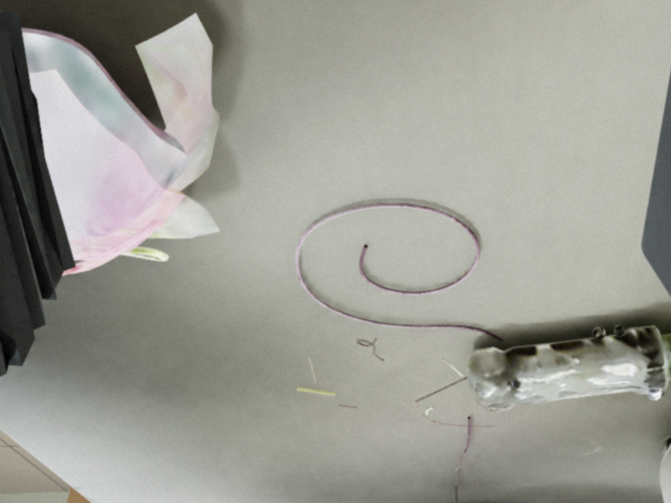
Along its own axes, the gripper should go toward the silver cylinder seen at <621, 362> by 9 cm to the right and 15 cm down.
The left/right displacement of the spot at <73, 417> relative to the tool tip is 13 cm to the left.
The horizontal and vertical correction to target the spot at <538, 354> is 7 cm to the right and 15 cm down.
